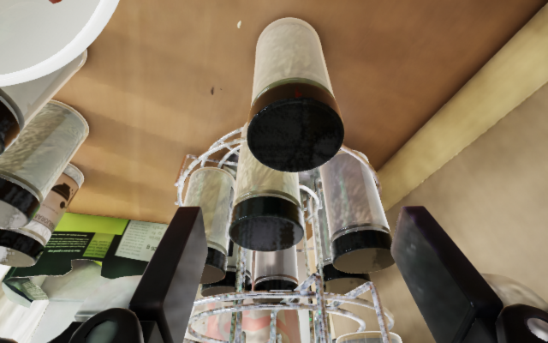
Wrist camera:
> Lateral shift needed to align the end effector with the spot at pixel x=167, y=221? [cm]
It comes to 14.6 cm to the left.
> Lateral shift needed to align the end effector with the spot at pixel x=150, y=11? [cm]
It comes to 8.4 cm to the left.
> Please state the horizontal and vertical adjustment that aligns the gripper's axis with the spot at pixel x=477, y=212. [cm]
Move the gripper 12.2 cm to the right and 4.4 cm down.
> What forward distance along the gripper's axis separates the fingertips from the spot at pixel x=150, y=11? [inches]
The spot at pixel x=150, y=11 is 4.4 in ahead.
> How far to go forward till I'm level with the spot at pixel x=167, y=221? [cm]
Approximately 19.5 cm.
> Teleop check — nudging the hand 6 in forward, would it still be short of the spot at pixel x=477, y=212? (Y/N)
N
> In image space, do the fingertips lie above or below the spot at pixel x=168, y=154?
The fingertips appear below the spot at pixel x=168, y=154 in the frame.
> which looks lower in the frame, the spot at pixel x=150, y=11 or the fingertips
The fingertips are lower in the frame.
